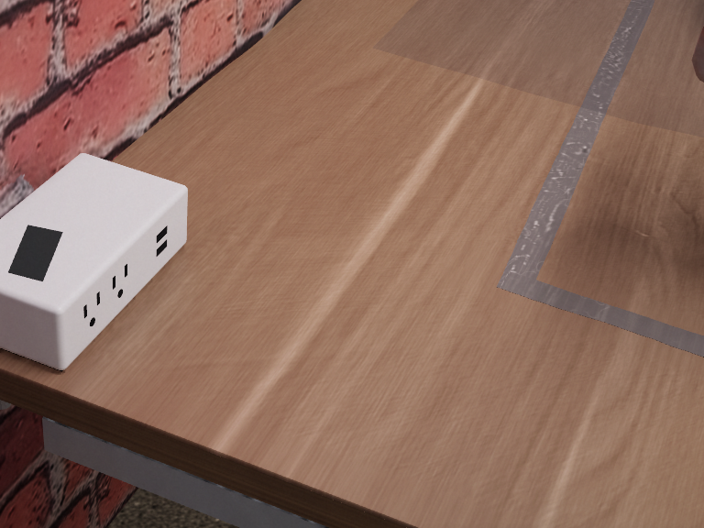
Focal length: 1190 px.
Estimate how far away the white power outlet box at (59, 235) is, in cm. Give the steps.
True span: about 8.5 cm
Endpoints: (22, 200), (129, 301)
Span in pixels = sqrt((129 - 22)^2 + (301 - 200)^2) = 147 px
Depth = focal length * true span / span in pixels = 1190 * 8.5 / 147 = 68.8 cm
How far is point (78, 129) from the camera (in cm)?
76.8
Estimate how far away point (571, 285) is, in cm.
75.2
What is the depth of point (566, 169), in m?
0.866
